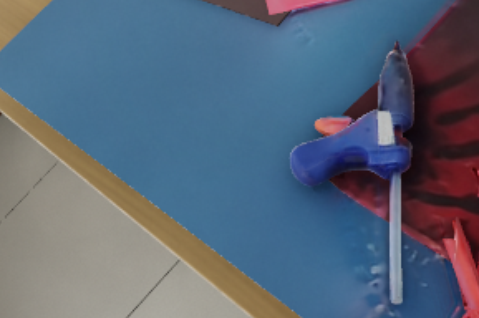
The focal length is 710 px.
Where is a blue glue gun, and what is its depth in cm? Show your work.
Position in the image: (350, 146)
Edge pixels: (290, 166), (402, 173)
Span in the image = sqrt((402 - 290)^2 + (173 - 166)^2) = 112 px
True span: about 8.8 cm
Depth = focal length * true span / span in the image = 710 * 8.8 / 112 = 55.8 cm
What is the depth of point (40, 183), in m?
2.02
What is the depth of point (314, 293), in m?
0.52
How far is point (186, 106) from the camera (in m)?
0.69
